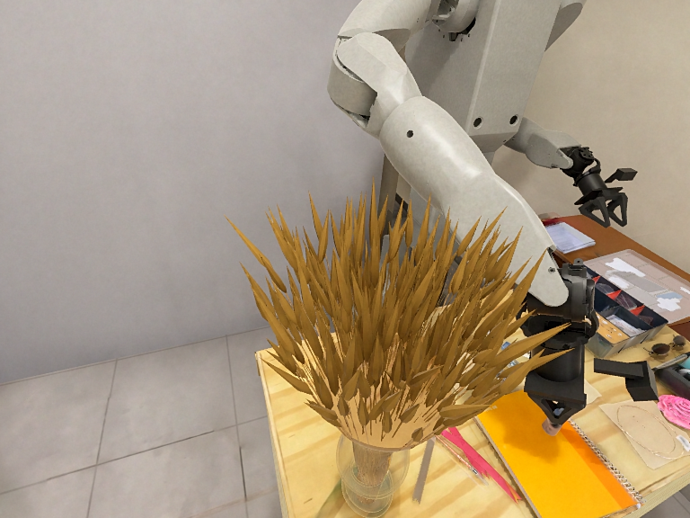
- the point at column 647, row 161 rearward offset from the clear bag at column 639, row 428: 0.72 m.
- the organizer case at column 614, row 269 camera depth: 0.91 m.
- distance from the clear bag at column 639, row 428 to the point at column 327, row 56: 1.36 m.
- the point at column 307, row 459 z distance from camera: 0.54 m.
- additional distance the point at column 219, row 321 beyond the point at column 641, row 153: 0.51 m.
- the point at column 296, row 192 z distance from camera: 1.57 m.
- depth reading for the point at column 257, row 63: 1.24 m.
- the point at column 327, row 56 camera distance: 1.30 m.
